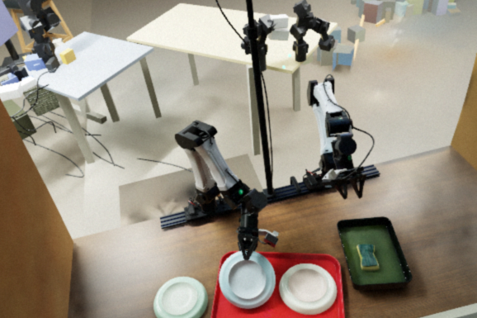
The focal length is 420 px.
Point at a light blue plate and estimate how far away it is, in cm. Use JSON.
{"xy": [235, 272], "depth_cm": 137.3}
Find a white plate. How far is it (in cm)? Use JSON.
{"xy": [294, 286], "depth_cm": 137.4}
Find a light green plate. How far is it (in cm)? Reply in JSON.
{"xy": [174, 305], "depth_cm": 138.9}
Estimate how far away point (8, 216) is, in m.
1.137
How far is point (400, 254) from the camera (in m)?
1.395
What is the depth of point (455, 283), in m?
1.326
